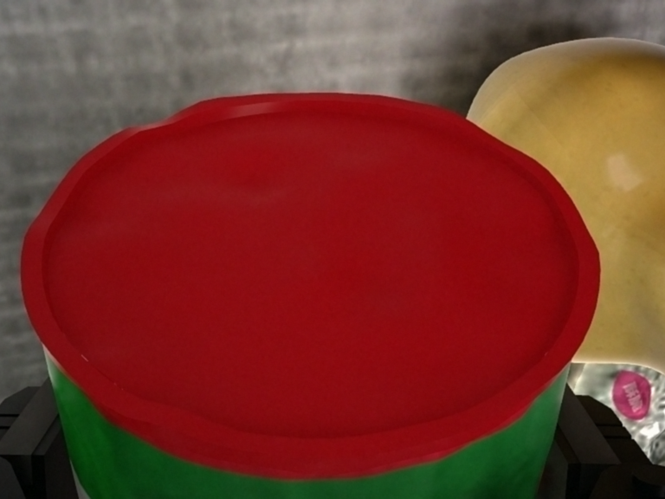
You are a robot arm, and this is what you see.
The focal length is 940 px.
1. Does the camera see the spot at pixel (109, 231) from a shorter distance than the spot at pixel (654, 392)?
yep
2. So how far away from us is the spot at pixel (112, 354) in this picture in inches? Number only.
3.8
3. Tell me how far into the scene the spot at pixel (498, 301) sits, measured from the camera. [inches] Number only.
4.1
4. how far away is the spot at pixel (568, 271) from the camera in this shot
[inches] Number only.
4.3
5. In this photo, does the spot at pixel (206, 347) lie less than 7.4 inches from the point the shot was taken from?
yep
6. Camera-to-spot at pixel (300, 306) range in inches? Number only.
4.0
